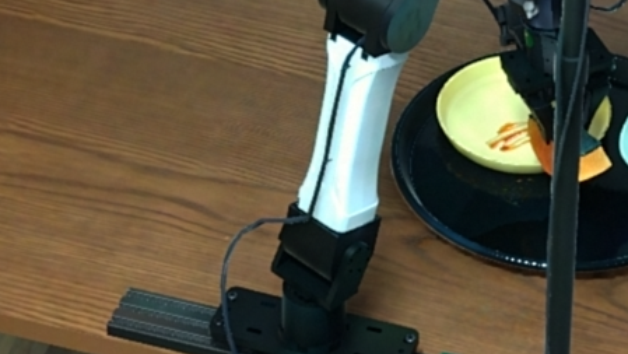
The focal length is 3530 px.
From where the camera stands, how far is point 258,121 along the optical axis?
3.777 m

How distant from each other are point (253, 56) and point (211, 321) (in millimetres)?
475

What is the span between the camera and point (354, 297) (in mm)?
3563

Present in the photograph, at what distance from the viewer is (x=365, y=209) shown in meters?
3.364

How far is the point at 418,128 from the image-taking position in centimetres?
375.9

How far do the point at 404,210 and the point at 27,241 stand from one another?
390 mm

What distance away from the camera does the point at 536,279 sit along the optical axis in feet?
11.754

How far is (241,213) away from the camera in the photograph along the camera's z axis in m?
3.662

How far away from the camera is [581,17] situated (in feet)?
10.141

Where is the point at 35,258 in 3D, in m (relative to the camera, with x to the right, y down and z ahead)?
(-0.283, 0.082, 3.610)

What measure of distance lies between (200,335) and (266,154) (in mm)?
303

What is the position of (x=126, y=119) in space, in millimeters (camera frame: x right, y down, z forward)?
(-200, -61, 3779)

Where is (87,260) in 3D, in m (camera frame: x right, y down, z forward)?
(-0.230, 0.085, 3.606)

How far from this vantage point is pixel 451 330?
352.4 cm

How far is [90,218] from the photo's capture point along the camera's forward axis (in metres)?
3.656
